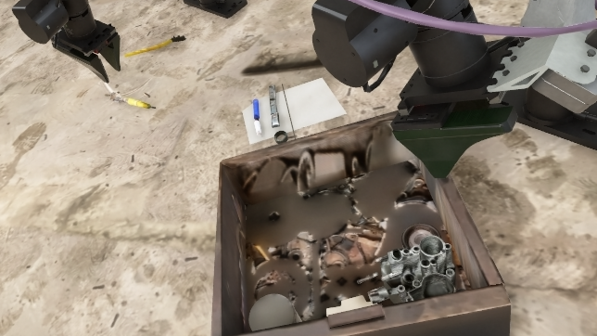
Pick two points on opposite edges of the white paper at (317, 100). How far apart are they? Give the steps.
Actual size ≈ 8.2 cm
Endpoints: (289, 110), (334, 95)
Size in the image = √((334 - 289)² + (110 - 95)²) = 47 px
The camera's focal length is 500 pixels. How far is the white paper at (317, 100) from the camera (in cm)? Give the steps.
Depth = focal length · actual size / size in the image = 500 · 8.2 / 47 = 87.2 cm
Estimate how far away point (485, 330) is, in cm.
46.9
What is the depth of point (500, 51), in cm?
42.1
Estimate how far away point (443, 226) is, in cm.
60.8
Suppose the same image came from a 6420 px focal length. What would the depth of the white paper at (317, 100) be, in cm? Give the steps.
Depth = focal length · actual size / size in the image = 6420 · 8.2 / 47 = 1120.1 cm
